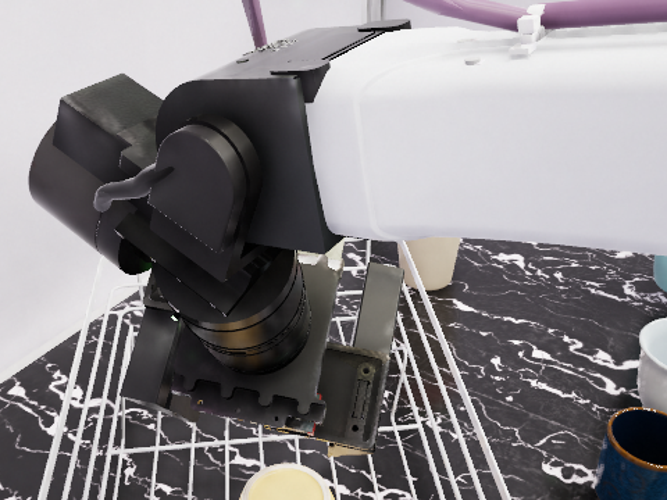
Is the surface at [545, 409] less than 1000 millimetres out from the lens?
A) Yes B) No
A
What's the depth of the white wire dish rack located at [192, 454] in this frame?
A) 1737 millimetres B) 1062 millimetres C) 649 millimetres D) 397 millimetres
C
does the surface at [360, 272] sit further than 720 millimetres away from the lens
A) Yes B) No
A
Determine whether the surface at [124, 79] is positioned at a distance of less than 700 millimetres from the camera.
A) No B) Yes
B
